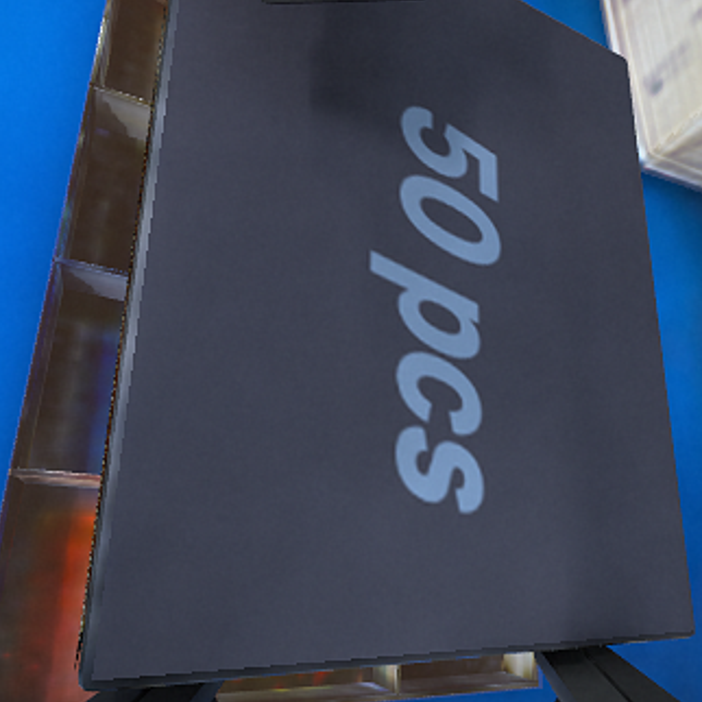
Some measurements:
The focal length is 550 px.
Estimate how far from the lens the dark box at pixel (378, 491) is.
[a] 8.2 centimeters
[b] 4.0 centimeters
[c] 34.8 centimeters
[d] 16.9 centimeters
-> a
Estimate how far from the lens pixel (304, 75) is.
[a] 5.3 centimeters
[b] 10.2 centimeters
-> b
Estimate how far from the lens pixel (230, 648) is.
[a] 6.7 centimeters
[b] 29.0 centimeters
[c] 14.0 centimeters
[d] 3.3 centimeters
-> a
Estimate how far from the lens pixel (424, 269) is.
[a] 9.9 centimeters
[b] 6.5 centimeters
[c] 4.3 centimeters
[d] 2.8 centimeters
-> a
Estimate how far from the lens pixel (537, 502) is.
[a] 13.6 centimeters
[b] 9.3 centimeters
-> b
